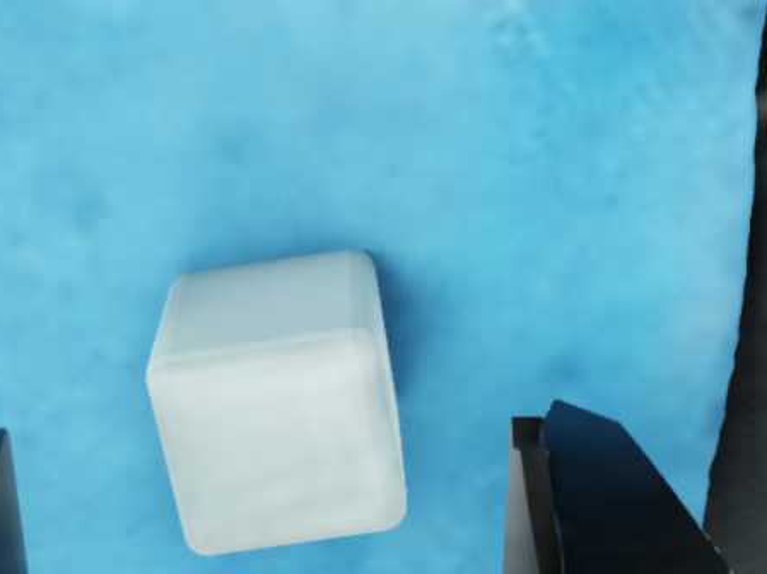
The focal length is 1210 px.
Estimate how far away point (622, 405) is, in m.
0.153
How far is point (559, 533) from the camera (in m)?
0.087
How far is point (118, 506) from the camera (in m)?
0.156
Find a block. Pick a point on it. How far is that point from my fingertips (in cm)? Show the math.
Where the fingertips would meet: at (258, 505), depth ≈ 11.3 cm
Block: at (272, 424), depth ≈ 12.4 cm
Forward = object depth - fingertip depth = 12.4 - 11.3 = 1.1 cm
Right of the fingertips ≈ 0.0 cm
Down from the fingertips ≈ -0.6 cm
Distance = √(forward² + right² + down²) = √(1.1² + 0.0² + (-0.6)²) = 1.3 cm
